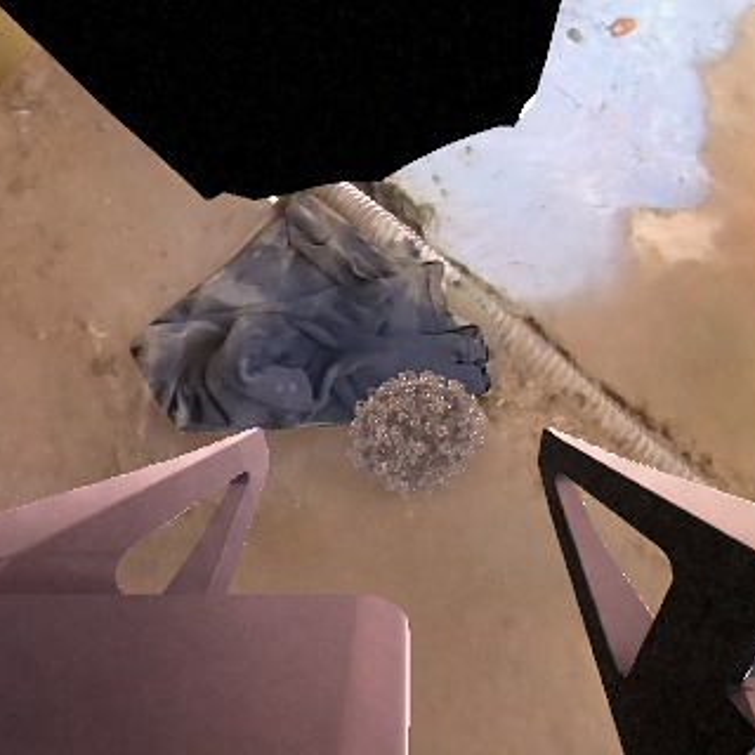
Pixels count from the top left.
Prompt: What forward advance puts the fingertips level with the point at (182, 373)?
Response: 9.4 centimetres or so.

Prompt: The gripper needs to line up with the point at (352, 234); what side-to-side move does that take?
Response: Roughly 3.7 centimetres left.

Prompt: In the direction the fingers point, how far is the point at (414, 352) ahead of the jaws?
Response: About 10.7 centimetres.

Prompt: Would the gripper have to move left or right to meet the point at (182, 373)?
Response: Left.

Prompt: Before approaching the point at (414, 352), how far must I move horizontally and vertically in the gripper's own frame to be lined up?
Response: Shift 0.4 centimetres right and 1.2 centimetres down.

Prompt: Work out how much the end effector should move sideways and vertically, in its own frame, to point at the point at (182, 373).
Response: You'd move 13.0 centimetres left and 2.0 centimetres down.

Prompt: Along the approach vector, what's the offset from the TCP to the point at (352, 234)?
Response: 16.2 centimetres in the pointing direction.

